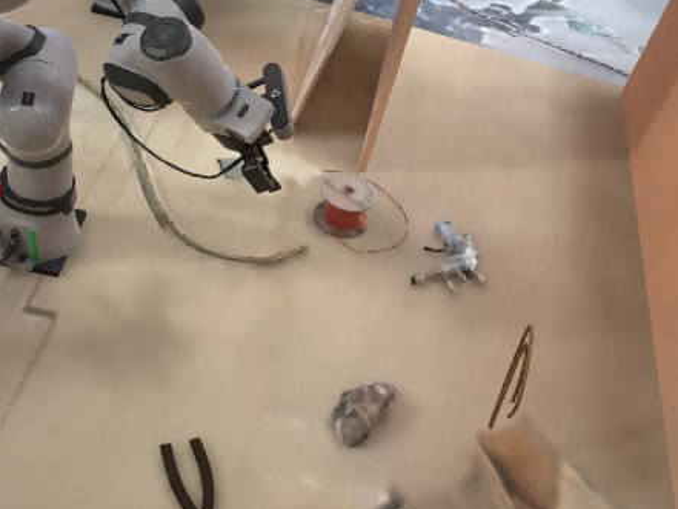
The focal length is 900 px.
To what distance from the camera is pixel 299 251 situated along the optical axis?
1.755 meters

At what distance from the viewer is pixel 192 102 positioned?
121.2cm

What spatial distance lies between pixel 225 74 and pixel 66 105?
305mm

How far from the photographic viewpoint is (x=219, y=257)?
1.707m

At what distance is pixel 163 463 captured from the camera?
4.507ft

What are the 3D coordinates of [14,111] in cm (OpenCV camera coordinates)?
(-48.2, -21.2, 130.5)

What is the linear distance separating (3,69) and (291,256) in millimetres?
638

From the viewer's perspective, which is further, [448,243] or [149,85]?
[448,243]

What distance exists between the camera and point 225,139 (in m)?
1.307

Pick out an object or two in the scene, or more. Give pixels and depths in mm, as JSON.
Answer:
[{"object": "dark brown pliers", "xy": [166, 455], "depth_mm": 1377}, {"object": "tan panel", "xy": [348, 0], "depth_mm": 1773}, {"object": "metal air gun", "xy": [458, 242], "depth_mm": 1850}]

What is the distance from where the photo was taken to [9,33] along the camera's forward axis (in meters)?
1.344

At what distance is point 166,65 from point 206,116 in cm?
11.5

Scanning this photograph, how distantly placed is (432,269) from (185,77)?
78.0 cm

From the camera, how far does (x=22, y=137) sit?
4.333 ft

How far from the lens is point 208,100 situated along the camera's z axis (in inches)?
47.95

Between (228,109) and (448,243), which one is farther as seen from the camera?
(448,243)

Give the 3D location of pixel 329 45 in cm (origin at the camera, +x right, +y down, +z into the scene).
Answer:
(-1.9, -43.3, 184.8)

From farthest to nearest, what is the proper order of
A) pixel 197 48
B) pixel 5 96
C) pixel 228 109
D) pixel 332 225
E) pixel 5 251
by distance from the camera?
pixel 332 225
pixel 5 251
pixel 5 96
pixel 228 109
pixel 197 48
